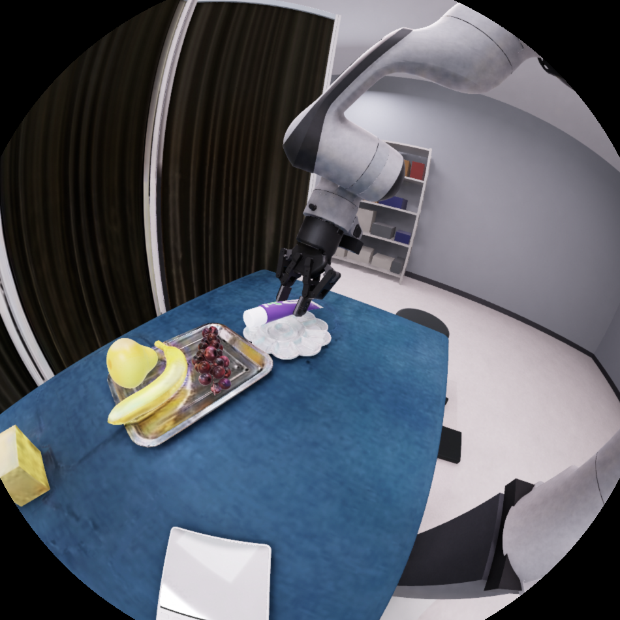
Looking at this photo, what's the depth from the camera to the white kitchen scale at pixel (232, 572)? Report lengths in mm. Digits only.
114
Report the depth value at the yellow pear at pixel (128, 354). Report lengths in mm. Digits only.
268
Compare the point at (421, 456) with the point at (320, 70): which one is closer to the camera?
point at (421, 456)
